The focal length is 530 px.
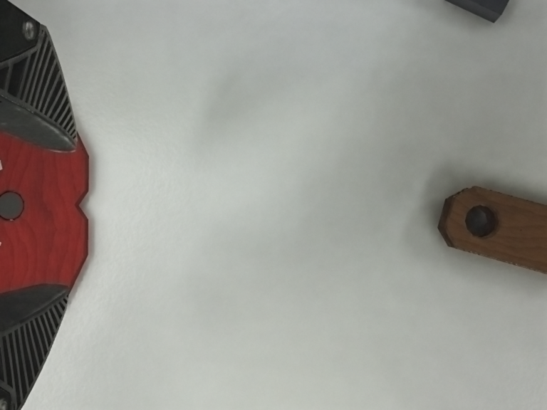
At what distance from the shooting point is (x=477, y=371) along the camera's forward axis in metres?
0.241

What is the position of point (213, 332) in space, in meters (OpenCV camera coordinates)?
(-0.029, 0.060, 0.250)

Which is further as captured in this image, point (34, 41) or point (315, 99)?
point (315, 99)

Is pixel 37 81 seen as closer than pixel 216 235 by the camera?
Yes

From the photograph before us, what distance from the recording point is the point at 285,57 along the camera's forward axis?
25.4cm

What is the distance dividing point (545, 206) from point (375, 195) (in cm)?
7.2

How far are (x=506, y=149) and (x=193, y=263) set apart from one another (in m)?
0.156

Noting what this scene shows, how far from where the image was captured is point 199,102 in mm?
255

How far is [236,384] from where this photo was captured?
0.248 metres

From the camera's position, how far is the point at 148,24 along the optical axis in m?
0.259

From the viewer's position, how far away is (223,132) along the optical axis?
254 mm

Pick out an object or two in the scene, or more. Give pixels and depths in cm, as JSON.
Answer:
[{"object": "handle", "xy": [502, 239], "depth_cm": 22.7}]

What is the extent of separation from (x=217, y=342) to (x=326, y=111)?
12.1 centimetres

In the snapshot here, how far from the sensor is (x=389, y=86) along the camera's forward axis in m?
0.250

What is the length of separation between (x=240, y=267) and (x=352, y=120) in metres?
0.088

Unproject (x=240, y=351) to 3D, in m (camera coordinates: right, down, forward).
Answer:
(-0.016, 0.069, 0.248)

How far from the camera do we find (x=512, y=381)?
24.0 cm
